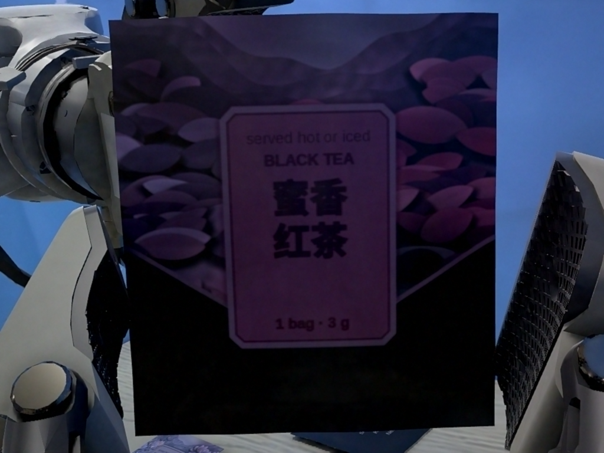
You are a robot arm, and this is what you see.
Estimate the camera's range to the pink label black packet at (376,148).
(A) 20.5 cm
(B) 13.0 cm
(B)
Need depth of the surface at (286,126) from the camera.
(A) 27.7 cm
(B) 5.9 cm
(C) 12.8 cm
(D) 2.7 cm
(C)
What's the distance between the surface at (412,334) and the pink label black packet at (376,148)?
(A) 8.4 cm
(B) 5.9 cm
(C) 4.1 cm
(C)
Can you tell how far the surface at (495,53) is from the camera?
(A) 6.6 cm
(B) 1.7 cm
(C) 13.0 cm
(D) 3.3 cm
(C)
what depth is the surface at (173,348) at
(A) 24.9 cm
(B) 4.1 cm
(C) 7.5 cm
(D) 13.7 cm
(D)
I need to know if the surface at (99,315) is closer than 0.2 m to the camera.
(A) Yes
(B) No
(A)
